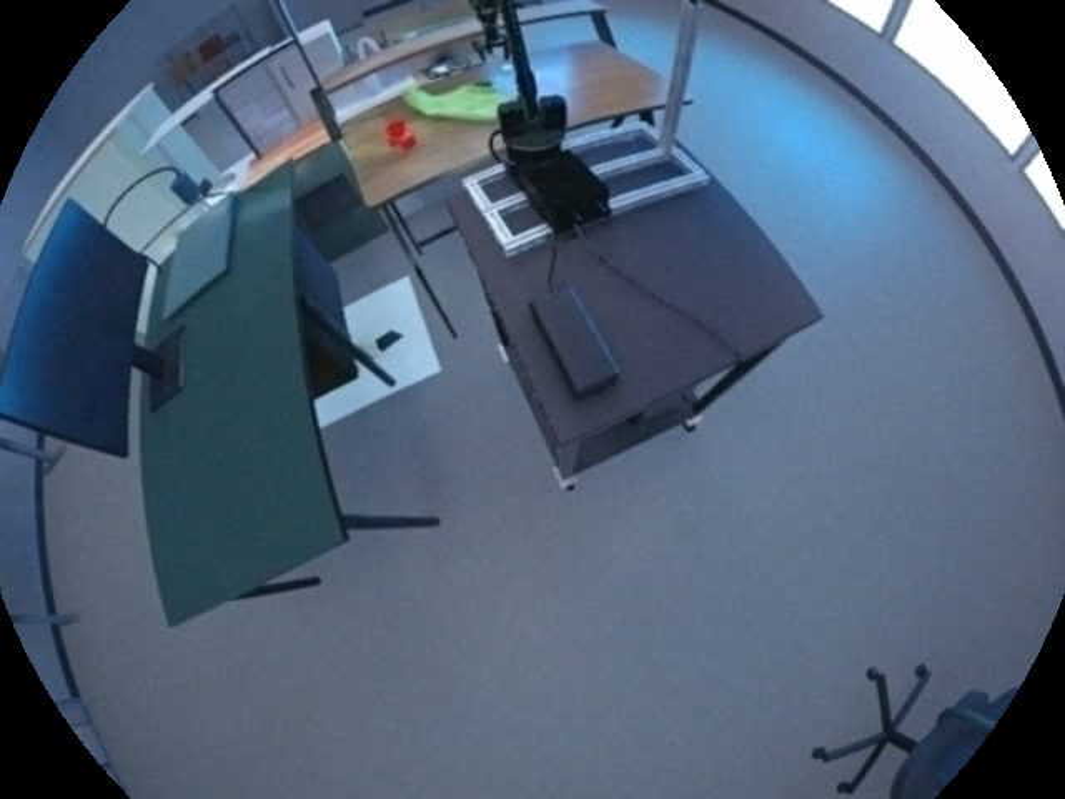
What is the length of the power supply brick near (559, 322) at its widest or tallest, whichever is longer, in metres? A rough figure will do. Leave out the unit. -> 0.14
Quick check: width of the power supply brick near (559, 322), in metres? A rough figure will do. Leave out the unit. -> 0.06
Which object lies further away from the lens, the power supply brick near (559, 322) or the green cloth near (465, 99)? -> green cloth
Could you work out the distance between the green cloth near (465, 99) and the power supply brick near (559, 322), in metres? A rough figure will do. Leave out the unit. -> 0.68
